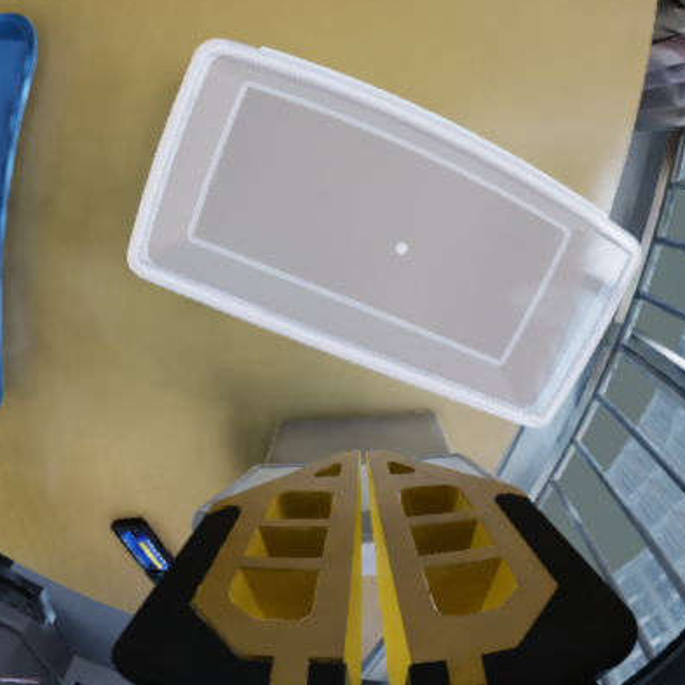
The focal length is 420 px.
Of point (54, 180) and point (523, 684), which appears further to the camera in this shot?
point (54, 180)

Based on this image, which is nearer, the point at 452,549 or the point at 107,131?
the point at 452,549

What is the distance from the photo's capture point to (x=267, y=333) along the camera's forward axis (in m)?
0.217

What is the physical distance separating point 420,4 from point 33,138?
0.217 metres

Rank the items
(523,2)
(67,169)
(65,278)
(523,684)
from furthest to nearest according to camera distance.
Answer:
1. (65,278)
2. (67,169)
3. (523,2)
4. (523,684)

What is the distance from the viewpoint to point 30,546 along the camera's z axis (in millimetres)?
307

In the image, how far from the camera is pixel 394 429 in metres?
0.220

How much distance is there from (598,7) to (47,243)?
33.3 centimetres

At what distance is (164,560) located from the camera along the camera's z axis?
28.0 cm

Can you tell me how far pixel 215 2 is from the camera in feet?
0.496

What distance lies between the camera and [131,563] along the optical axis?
30.0 centimetres

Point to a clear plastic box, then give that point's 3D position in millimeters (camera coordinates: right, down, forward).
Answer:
(307,149), at (-12, -64, 130)

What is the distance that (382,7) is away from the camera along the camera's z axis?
154 millimetres

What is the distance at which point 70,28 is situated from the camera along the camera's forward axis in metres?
0.150

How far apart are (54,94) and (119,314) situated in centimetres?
13.2

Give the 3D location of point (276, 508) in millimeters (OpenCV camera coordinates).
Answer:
(-12, 30, 73)

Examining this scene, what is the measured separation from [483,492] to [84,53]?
0.256 m

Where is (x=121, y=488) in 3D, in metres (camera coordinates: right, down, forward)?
(-0.159, 0.107, 0.264)
